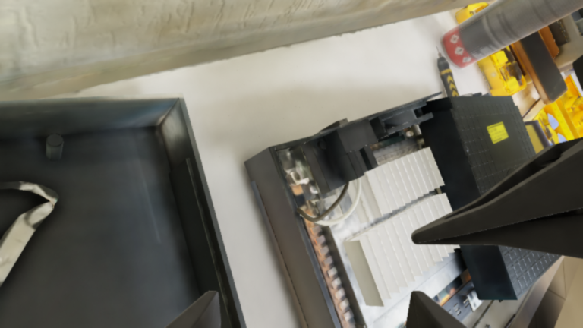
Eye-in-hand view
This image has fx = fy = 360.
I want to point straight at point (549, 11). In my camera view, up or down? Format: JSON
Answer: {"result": "up"}
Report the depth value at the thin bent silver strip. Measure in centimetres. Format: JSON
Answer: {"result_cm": 18.3}
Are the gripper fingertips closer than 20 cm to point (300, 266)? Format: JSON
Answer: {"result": true}
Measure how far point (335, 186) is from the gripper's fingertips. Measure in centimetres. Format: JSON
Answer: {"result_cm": 12.0}
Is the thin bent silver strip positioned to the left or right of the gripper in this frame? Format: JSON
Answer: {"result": "left"}
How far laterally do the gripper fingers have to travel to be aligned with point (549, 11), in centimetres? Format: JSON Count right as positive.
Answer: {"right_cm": 24.8}
